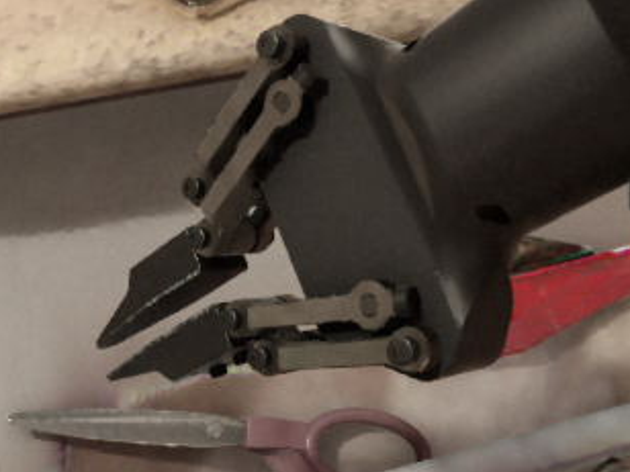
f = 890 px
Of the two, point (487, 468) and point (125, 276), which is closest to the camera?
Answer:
Point (487, 468)
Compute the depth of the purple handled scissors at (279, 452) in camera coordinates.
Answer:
41.5 centimetres
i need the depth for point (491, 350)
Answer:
20.8 centimetres
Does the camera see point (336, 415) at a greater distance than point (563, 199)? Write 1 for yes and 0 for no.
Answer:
1
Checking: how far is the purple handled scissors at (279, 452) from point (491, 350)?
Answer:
22.7 centimetres
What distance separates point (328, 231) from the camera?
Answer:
21.3 centimetres
